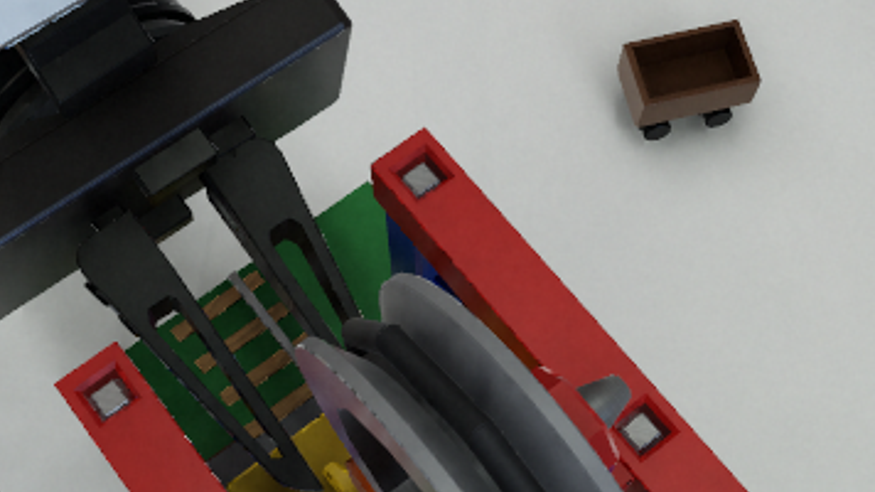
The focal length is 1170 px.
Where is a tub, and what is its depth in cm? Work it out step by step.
Position in the image: (728, 72)
Opposite edges: (624, 95), (756, 66)
Apparent size = √((756 − 624)² + (95 − 66)²) = 135 px
True size ≈ 4.6 cm
Distance = focal length × true size ÷ apparent size = 1170 × 4.6 ÷ 135 = 39.9 cm
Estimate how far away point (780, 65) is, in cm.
44.1
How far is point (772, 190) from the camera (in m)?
0.42
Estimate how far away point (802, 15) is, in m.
0.45
